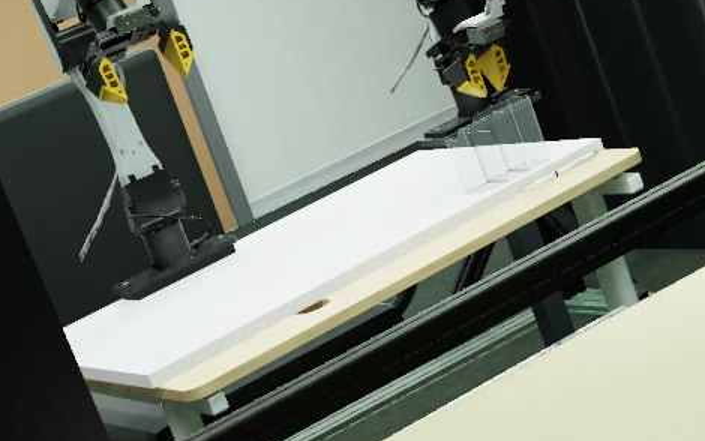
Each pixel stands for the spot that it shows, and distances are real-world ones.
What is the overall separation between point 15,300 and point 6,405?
0.283 ft

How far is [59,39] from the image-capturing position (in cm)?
311.3

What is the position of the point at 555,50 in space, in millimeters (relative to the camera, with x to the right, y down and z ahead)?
(475, -398, 4779)

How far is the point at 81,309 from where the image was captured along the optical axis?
3.633m

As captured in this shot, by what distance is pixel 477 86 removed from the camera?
2.940m

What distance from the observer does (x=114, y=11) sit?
286.2cm

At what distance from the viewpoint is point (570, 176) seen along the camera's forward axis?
9.658ft

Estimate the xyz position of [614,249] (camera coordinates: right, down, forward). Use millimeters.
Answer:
(272, 31, 2128)

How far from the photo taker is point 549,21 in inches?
187.13

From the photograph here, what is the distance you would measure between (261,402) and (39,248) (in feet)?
5.554

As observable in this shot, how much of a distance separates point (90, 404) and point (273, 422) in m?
0.288

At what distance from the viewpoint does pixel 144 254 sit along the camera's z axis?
369.4 cm

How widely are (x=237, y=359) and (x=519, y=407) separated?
3.020 feet

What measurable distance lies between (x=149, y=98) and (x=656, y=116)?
1.373 m

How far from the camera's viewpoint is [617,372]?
176.4cm

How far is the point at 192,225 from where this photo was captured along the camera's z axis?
12.279 feet

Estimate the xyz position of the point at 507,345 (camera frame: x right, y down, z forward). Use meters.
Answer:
(0.340, 0.275, 4.493)
